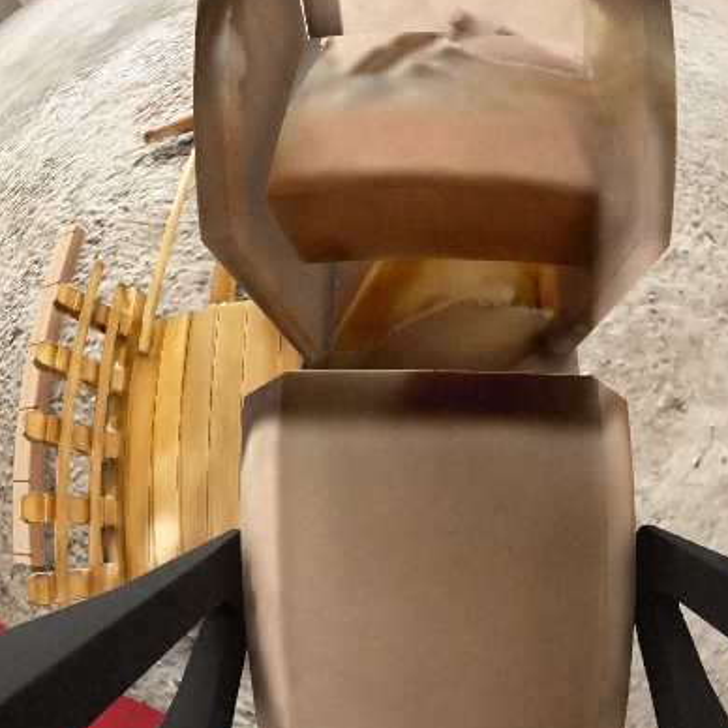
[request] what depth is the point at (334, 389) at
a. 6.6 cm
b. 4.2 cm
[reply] a
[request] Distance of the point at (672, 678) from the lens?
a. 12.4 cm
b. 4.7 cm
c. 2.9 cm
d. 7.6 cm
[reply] b
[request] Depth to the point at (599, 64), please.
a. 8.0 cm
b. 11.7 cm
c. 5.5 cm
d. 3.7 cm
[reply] a
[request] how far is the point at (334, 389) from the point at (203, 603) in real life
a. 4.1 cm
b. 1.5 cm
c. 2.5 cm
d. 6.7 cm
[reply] a
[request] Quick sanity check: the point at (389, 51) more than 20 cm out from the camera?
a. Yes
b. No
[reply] b
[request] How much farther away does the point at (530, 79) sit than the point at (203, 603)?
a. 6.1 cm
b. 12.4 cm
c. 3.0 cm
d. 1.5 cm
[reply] c
